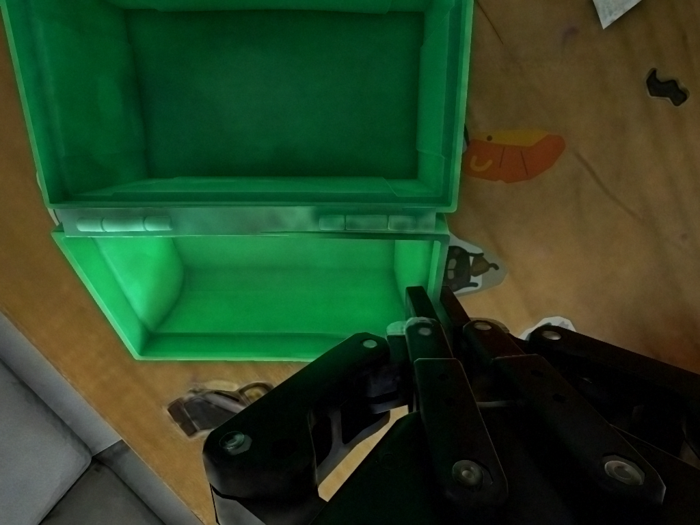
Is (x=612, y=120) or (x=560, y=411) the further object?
(x=612, y=120)

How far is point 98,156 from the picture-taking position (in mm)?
151

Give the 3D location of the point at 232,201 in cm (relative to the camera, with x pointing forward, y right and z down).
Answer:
(13.4, -4.1, -2.1)

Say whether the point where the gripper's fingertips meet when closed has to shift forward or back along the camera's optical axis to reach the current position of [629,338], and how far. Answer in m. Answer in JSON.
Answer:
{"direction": "forward", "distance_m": 0.037}

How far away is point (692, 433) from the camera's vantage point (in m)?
0.09

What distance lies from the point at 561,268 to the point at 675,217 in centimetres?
5.5

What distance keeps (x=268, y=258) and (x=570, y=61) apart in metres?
0.16

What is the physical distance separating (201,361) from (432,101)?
0.18 metres

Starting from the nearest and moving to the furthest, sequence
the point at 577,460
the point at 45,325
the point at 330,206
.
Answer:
the point at 577,460
the point at 330,206
the point at 45,325

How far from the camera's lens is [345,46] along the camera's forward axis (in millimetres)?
164

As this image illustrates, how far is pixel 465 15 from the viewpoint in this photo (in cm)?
10.9

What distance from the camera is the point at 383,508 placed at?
0.217ft

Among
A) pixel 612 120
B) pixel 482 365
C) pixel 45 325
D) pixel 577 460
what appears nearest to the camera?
pixel 577 460

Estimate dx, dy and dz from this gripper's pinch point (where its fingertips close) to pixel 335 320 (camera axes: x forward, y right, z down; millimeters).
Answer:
(23, -40, 10)

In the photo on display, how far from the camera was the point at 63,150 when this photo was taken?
0.13 m

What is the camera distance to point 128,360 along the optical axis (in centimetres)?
22.3

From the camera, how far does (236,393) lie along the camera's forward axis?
226 mm

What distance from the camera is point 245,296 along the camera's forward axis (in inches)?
7.79

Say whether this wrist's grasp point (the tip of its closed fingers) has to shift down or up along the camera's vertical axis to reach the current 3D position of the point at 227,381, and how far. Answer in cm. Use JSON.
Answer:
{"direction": "down", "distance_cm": 4.9}

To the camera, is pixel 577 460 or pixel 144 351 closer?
pixel 577 460

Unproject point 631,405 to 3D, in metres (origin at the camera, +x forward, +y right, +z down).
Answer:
(0.098, 0.071, 0.036)

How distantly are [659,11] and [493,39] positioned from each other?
66 mm

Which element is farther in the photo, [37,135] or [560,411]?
[37,135]

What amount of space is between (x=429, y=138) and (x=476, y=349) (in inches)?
3.19

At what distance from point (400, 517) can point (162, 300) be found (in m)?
0.16

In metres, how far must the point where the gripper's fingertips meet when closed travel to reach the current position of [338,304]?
0.05

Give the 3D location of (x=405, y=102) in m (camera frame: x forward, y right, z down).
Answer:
(0.170, 0.024, -0.070)
